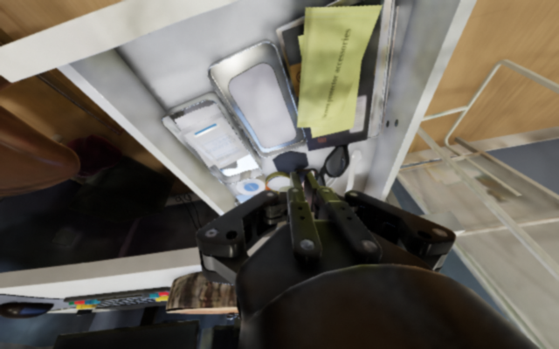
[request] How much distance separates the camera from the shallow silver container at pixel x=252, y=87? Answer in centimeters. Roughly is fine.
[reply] Roughly 22 cm
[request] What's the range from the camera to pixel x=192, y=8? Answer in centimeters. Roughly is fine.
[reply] Roughly 11 cm
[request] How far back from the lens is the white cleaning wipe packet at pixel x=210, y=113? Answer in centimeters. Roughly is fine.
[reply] Roughly 23 cm
